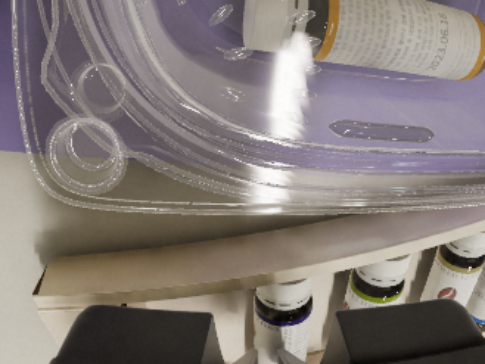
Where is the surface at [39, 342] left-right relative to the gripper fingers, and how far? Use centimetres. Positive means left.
+11.6
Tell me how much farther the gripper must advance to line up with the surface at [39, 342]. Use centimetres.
0.7
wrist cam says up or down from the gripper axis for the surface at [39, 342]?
down
